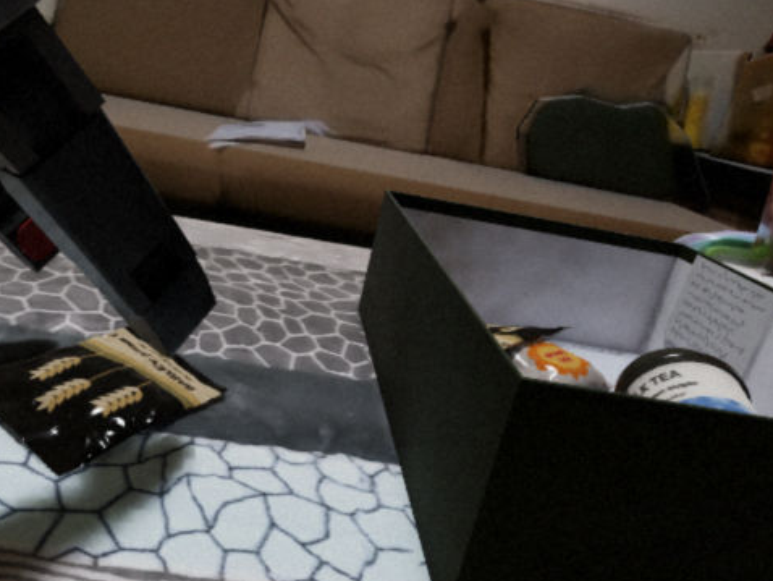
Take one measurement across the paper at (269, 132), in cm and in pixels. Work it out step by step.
Actual span ≈ 20.3 cm
Opposite edges: (220, 127), (305, 136)
Span in the image = sqrt((305 - 220)^2 + (136 - 127)^2) = 85 px
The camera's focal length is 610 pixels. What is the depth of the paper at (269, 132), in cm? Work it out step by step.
Distance from the camera = focal length * actual span / span in the image = 610 * 20.3 / 85 = 145.7 cm
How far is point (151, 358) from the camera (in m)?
0.409
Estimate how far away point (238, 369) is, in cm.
43.4
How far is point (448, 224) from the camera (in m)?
0.560
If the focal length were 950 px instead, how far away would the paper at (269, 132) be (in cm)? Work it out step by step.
Distance from the camera = focal length * actual span / span in the image = 950 * 20.3 / 85 = 226.9 cm
